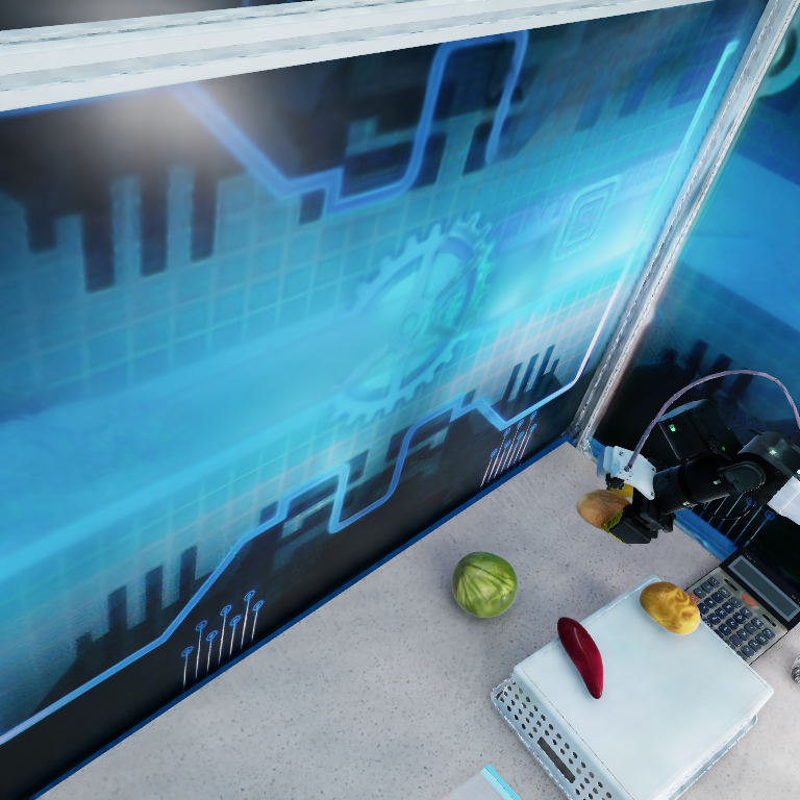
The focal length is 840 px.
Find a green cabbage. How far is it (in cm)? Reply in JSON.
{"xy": [482, 584], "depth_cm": 122.7}
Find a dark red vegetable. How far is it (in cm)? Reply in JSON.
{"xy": [584, 658], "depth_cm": 111.9}
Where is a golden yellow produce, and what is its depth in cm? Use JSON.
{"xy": [681, 610], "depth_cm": 118.3}
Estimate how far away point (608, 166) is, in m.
1.079
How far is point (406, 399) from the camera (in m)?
1.065
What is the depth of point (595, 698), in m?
1.101
